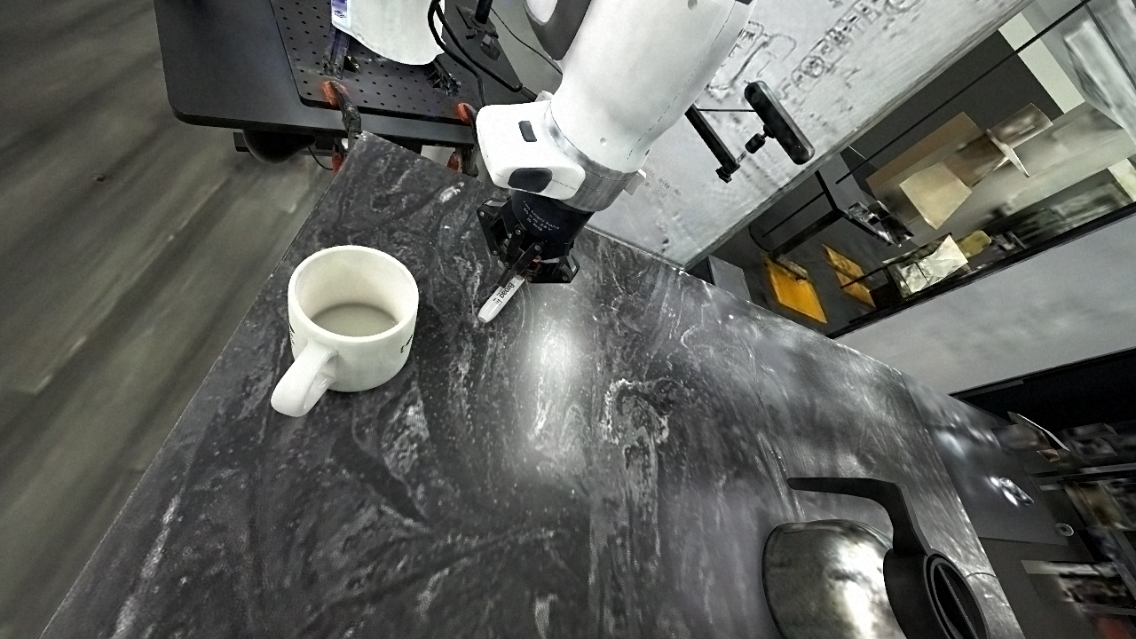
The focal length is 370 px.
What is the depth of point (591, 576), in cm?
37.1
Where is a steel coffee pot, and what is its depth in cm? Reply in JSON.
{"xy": [818, 576], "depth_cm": 40.7}
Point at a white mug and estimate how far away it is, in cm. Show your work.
Pixel: (340, 332)
Edge pixels: (338, 391), (361, 246)
Apparent size = √((361 - 338)² + (391 - 246)²) = 147 px
Real size ≈ 13.1 cm
Depth = focal length × real size / apparent size = 370 × 13.1 / 147 = 33.0 cm
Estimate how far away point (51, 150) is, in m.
1.15
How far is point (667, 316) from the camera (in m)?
0.62
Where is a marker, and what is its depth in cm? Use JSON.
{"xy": [490, 311], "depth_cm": 44.6}
